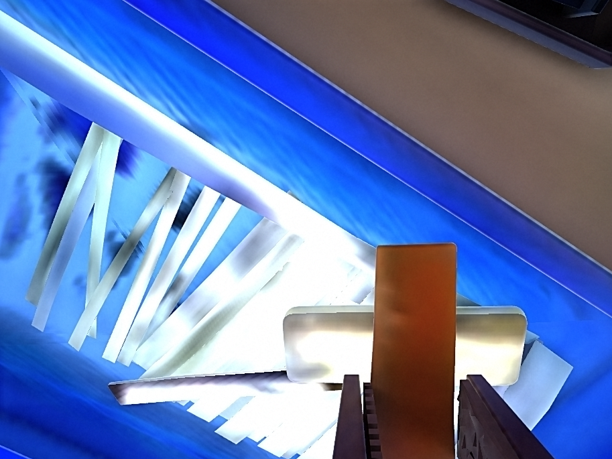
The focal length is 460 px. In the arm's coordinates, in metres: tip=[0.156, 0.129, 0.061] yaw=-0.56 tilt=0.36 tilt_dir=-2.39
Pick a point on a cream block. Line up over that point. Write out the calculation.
Cream block: pixel (338, 339)
Where the gripper would land: (409, 353)
Error right in the image ~ -0.022 m
Error up in the image ~ 0.003 m
Image right, in the arm's axes = (cos(yaw), sin(yaw)) = (cos(-0.56), sin(-0.56)) = (0.847, -0.531)
Image up, in the arm's axes = (-sin(yaw), cos(yaw)) = (0.531, 0.847)
Move = error right * image right + error up * image up = -0.022 * (0.847, -0.531) + 0.003 * (0.531, 0.847) = (-0.017, 0.014) m
New position = tip + move = (0.156, 0.129) + (-0.017, 0.014) = (0.139, 0.143) m
Distance to move = sqrt((-0.017)**2 + 0.014**2) = 0.022 m
Lined up already (within 0.02 m)? 0.022 >= 0.02, so no
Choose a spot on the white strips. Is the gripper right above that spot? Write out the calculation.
White strips: pixel (213, 315)
Where the gripper would land: (409, 353)
Error right in the image ~ -0.066 m
Error up in the image ~ -0.001 m
Image right, in the arm's axes = (cos(yaw), sin(yaw)) = (cos(-0.56), sin(-0.56)) = (0.847, -0.531)
Image up, in the arm's axes = (-sin(yaw), cos(yaw)) = (0.531, 0.847)
Move = error right * image right + error up * image up = -0.066 * (0.847, -0.531) + (-0.001) * (0.531, 0.847) = (-0.056, 0.034) m
New position = tip + move = (0.156, 0.129) + (-0.056, 0.034) = (0.100, 0.163) m
Distance to move = sqrt((-0.056)**2 + 0.034**2) = 0.066 m
Lined up (within 0.02 m)? 0.066 >= 0.02, so no
